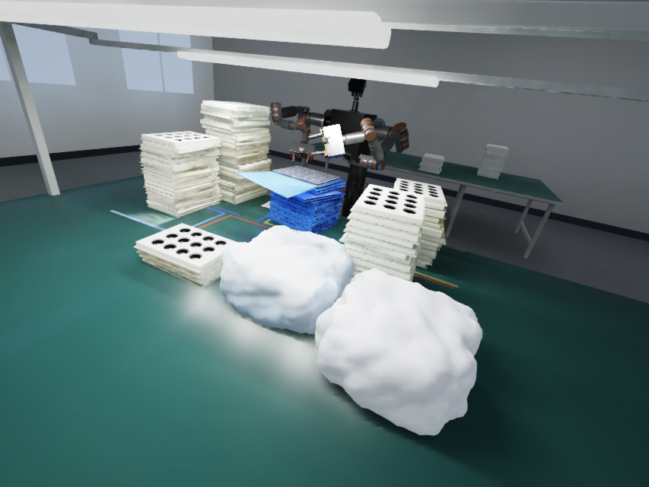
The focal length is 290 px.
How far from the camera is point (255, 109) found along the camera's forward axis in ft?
5.662

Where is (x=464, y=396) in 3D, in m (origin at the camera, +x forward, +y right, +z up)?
(0.680, 0.319, -0.350)

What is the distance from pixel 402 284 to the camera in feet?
2.927

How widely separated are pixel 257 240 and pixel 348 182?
163.4cm

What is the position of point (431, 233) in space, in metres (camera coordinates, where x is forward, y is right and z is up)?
(1.349, 0.486, 0.046)

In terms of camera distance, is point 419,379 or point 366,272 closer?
point 419,379

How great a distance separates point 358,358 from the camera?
2.231ft

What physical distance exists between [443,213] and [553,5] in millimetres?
1071

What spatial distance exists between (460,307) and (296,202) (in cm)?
102.6

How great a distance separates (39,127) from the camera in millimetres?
1514

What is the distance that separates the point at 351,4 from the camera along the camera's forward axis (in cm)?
39.1

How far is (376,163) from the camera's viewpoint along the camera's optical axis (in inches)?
67.06

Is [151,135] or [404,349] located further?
[151,135]

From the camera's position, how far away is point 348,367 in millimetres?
701

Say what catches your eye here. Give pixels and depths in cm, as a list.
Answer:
- white lumpy mass (364, 344): 68.4 cm
- white tray (170, 138): 153.9 cm
- blue board (277, 183): 144.6 cm

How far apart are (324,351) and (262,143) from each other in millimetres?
1537

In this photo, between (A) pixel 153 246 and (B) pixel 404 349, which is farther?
(A) pixel 153 246

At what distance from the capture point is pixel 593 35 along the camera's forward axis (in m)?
0.328
